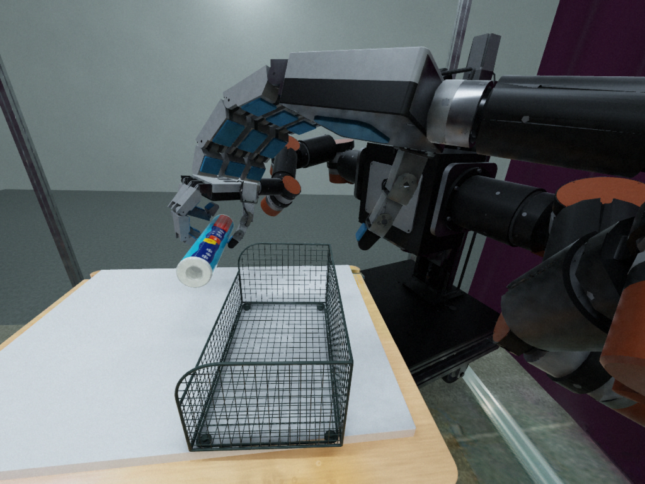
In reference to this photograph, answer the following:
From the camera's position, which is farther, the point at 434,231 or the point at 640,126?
the point at 434,231

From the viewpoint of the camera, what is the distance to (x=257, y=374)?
475 millimetres

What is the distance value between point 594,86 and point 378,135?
0.409 feet

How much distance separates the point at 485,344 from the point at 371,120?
111.2 centimetres

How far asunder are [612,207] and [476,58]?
0.626 meters

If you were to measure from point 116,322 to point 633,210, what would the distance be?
0.910 meters

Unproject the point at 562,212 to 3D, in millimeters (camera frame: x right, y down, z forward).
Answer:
(375, -46, 421)

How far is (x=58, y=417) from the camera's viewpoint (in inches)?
15.50

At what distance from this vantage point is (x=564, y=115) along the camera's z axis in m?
0.139

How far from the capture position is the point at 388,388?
462 millimetres

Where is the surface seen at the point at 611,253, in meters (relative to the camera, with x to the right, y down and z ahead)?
(0.159, 0.006, 0.148)

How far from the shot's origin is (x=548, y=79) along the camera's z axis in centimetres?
14.7

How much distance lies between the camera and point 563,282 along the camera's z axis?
0.175 metres

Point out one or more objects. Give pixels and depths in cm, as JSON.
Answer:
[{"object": "black wire basket", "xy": [332, 438], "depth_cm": 37.9}, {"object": "blue plastic wrap roll", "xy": [201, 262], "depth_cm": 45.3}]

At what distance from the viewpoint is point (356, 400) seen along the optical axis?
0.439m

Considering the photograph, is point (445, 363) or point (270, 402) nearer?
point (270, 402)

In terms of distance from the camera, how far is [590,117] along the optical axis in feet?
0.437

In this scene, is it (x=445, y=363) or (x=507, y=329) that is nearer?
(x=507, y=329)
